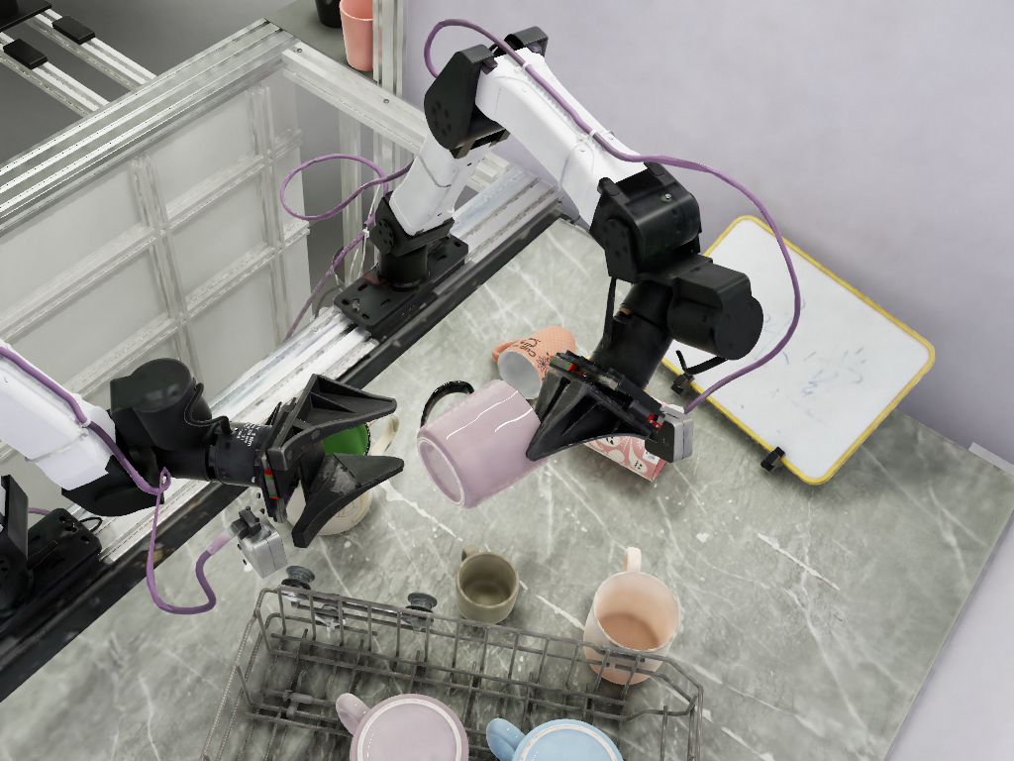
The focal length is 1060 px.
distance the small olive green cup seen at column 486, row 595 to the purple cup seen at column 480, row 455 - 11.4 inches
object width the purple cup seen at column 480, row 455 - 4.5 inches
